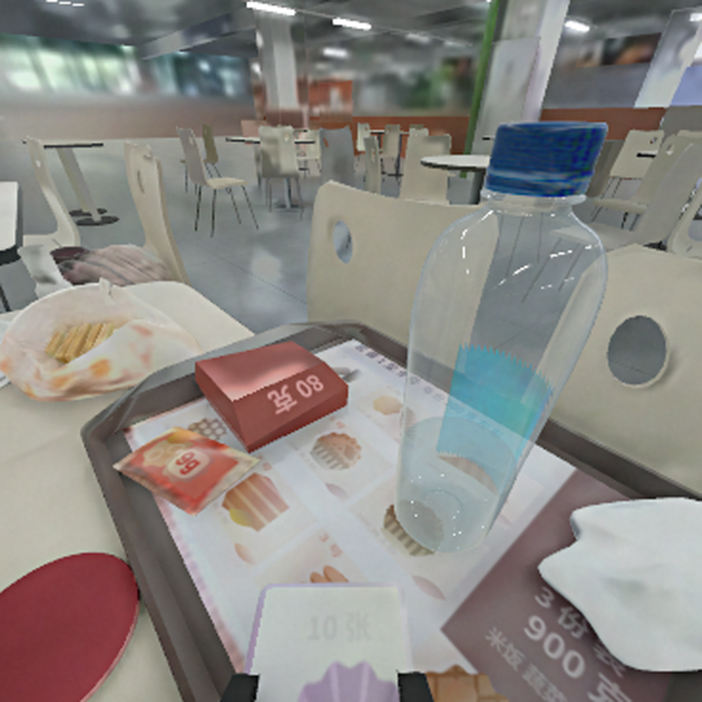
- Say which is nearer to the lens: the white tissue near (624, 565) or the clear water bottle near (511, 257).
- the clear water bottle
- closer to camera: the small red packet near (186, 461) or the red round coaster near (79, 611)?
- the red round coaster
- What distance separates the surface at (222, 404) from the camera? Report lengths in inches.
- 10.9 inches
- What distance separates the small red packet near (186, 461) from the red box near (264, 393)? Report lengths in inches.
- 3.1 inches
